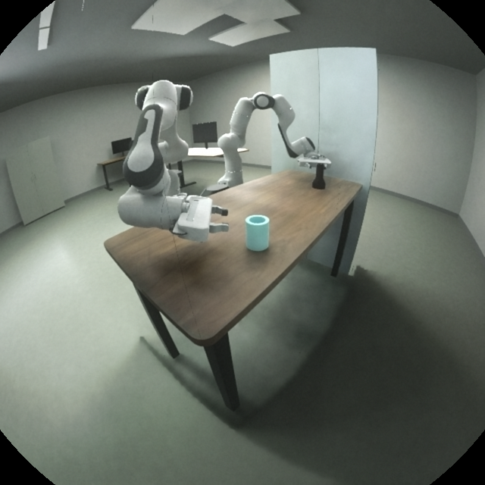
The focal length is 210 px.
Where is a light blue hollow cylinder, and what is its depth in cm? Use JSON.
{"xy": [259, 229], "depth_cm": 54.5}
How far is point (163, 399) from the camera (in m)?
0.798
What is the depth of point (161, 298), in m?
0.430
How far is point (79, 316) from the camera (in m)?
1.217
